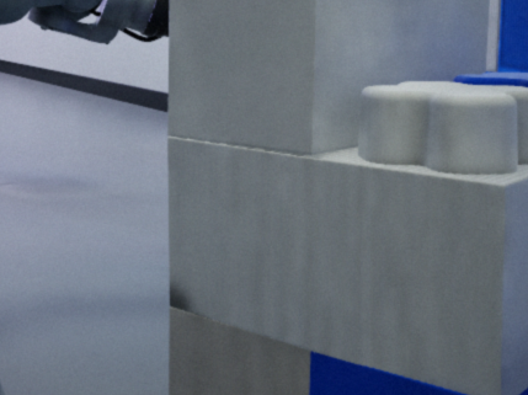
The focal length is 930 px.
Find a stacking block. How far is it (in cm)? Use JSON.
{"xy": [468, 190], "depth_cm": 61.6}
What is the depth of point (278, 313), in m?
0.730
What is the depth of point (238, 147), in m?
0.746
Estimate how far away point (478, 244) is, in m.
0.614
